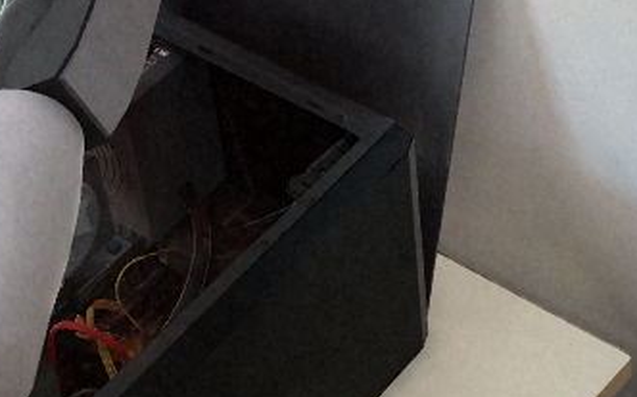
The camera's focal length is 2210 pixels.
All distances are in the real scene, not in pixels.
[INFO] distance from the spot at x=217, y=50 to the spot at x=440, y=87: 0.6 ft
[INFO] the spot at x=350, y=351 distance to camera: 5.4 ft
[INFO] range to the spot at x=217, y=50: 5.5 ft
[INFO] the spot at x=275, y=252 depth: 5.0 ft
[INFO] the spot at x=223, y=373 depth (from camera): 4.9 ft
[INFO] true distance the spot at x=275, y=252 to the spot at x=223, y=373: 0.3 ft
[INFO] the spot at x=440, y=87 distance from lens: 5.3 ft
